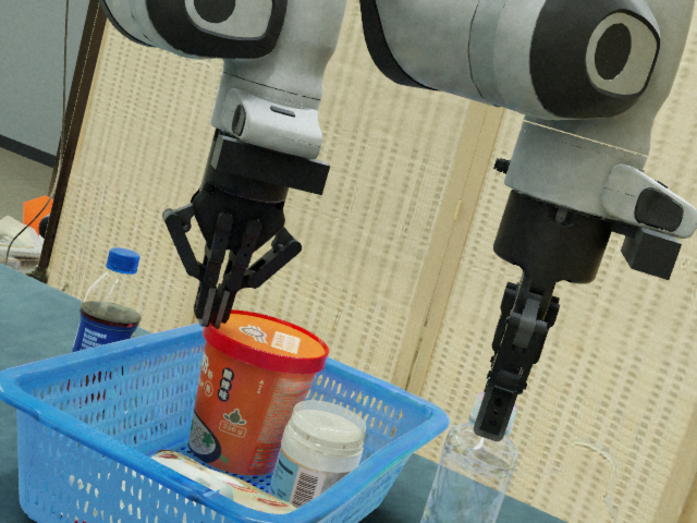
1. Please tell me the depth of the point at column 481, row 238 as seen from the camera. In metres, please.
About 1.48 m
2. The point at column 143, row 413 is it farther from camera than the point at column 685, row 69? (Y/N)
N
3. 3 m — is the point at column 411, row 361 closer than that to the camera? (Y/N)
Y
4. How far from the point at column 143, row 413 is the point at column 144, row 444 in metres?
About 0.03 m
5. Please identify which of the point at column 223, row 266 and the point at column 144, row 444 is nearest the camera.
The point at column 144, row 444
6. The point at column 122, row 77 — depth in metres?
About 2.01 m
